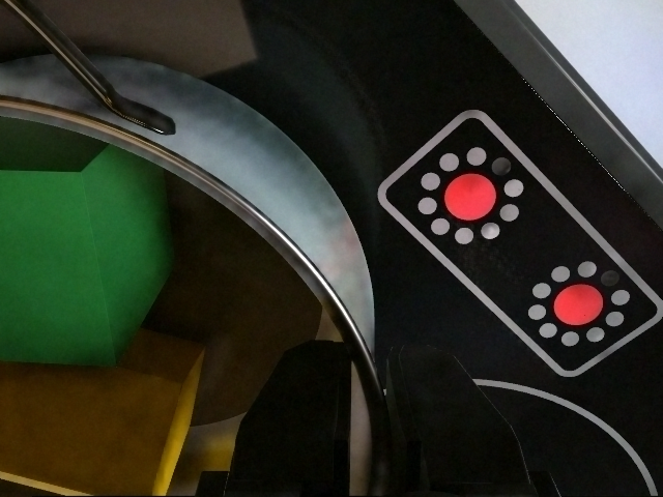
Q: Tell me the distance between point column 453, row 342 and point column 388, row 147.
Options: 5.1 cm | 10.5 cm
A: 5.1 cm
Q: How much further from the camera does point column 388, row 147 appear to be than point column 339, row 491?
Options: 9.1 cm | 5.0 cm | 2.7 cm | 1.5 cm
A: 5.0 cm
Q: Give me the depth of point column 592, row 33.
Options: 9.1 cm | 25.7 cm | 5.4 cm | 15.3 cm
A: 15.3 cm
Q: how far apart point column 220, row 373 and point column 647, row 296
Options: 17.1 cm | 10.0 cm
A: 10.0 cm
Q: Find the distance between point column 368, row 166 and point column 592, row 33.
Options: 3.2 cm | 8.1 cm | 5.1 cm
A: 5.1 cm
